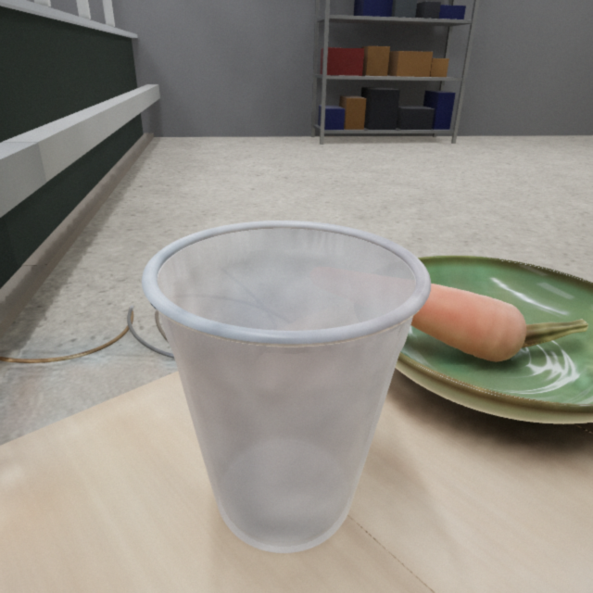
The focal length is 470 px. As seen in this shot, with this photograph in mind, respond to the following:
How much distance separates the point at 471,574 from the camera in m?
0.19

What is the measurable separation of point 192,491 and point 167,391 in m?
0.08

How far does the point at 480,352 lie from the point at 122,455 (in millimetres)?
223

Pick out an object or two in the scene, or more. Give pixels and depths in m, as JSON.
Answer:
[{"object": "orange tapered cylinder", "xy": [447, 311], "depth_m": 0.294}, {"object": "translucent cup", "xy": [316, 346], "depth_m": 0.132}]

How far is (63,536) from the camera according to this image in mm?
205

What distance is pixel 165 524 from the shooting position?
0.21m

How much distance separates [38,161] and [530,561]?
139.5 centimetres

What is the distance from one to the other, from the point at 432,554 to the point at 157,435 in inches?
5.99

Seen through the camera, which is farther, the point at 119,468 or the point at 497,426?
the point at 497,426

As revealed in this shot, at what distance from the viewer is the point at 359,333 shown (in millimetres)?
131

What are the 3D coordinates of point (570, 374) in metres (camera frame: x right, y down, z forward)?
(0.178, 0.051, 0.304)

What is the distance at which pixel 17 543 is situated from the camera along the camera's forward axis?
7.92 inches

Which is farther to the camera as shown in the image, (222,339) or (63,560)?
(63,560)

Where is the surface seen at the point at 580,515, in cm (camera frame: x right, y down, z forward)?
(13.3, 10.3, 21.9)

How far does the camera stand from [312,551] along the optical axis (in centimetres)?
20.0

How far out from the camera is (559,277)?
1.221ft

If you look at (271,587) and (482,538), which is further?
(482,538)

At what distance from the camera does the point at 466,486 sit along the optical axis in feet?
0.76
